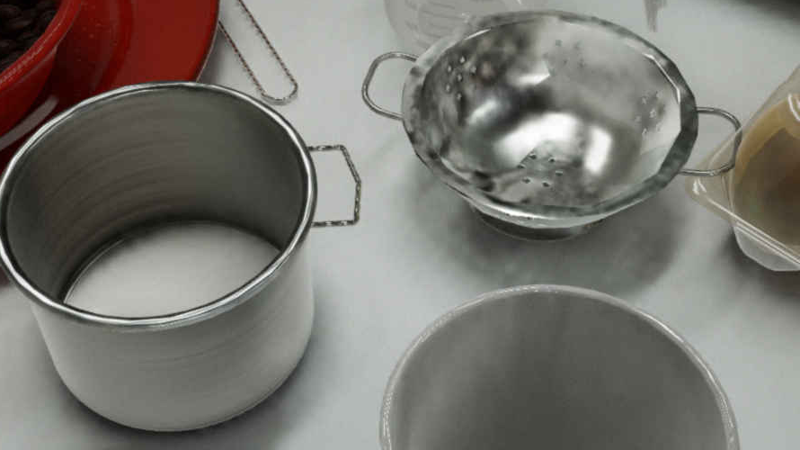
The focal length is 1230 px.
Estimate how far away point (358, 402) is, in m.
0.40
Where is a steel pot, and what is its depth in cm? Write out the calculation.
Pixel: (195, 185)
Endpoints: (59, 113), (297, 363)
Apparent size = √((297 − 59)² + (363 − 113)²) = 345 px
Actual size ≈ 11.0 cm
Distance = focal length × actual size ÷ apparent size = 1230 × 11.0 ÷ 345 = 39.2 cm
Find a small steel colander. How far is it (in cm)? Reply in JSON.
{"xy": [481, 154], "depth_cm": 45.2}
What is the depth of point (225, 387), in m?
0.38
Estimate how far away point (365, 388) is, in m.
0.40
